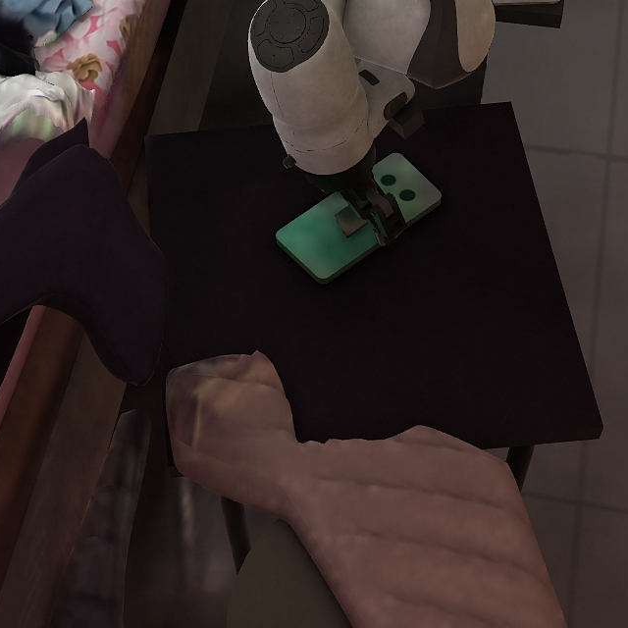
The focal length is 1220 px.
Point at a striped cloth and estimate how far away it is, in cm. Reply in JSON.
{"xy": [378, 526], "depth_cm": 108.7}
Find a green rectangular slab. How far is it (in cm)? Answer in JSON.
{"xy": [323, 245], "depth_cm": 129.2}
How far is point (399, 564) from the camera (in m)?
1.060
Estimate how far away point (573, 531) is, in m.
1.602
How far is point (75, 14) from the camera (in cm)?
134.6
